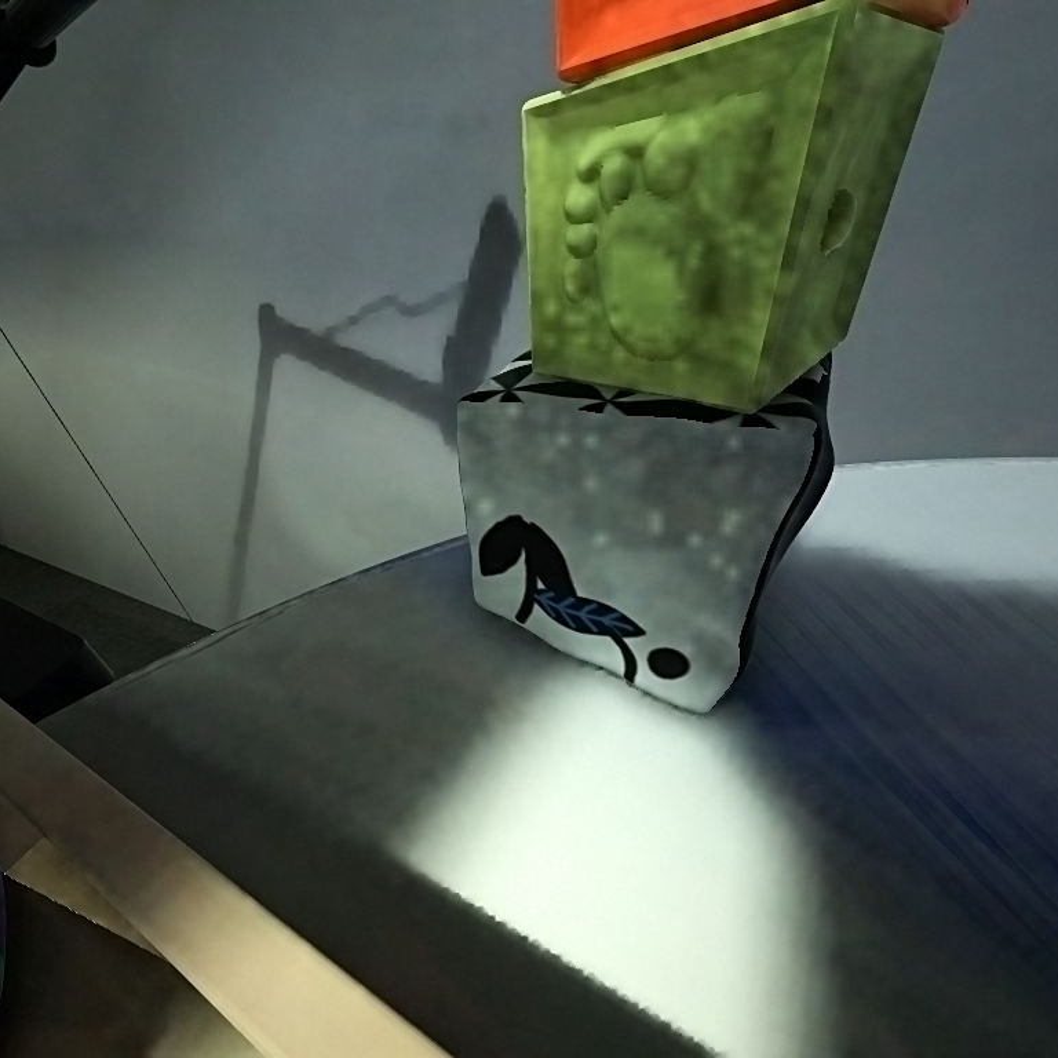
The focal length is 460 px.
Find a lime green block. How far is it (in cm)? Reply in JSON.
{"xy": [663, 172], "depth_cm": 7.9}
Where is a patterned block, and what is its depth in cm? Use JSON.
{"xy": [649, 503], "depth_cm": 10.2}
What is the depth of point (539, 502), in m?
0.118
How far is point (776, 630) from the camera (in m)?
0.144
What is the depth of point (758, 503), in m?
0.090
